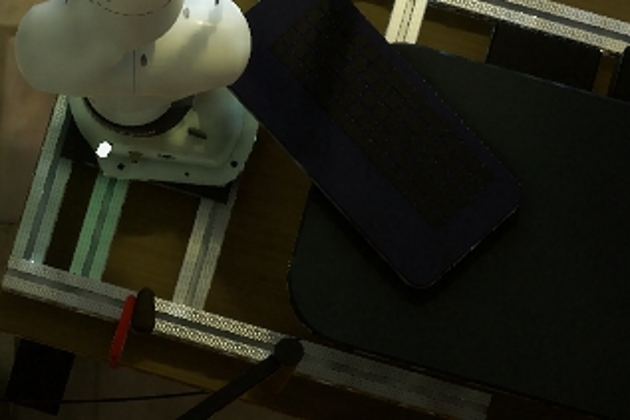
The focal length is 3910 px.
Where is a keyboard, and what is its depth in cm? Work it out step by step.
Location: (390, 136)
Opposite edges: (254, 6), (474, 246)
Size in pixels = √((474 − 254)² + (246 − 6)²) = 326 px
Actual size ≈ 36.9 cm
Distance from the camera = focal length × actual size ÷ size in pixels = 3910 × 36.9 ÷ 326 = 442.6 cm
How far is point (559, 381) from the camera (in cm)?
439.2
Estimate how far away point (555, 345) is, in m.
4.400
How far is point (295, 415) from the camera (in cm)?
457.8
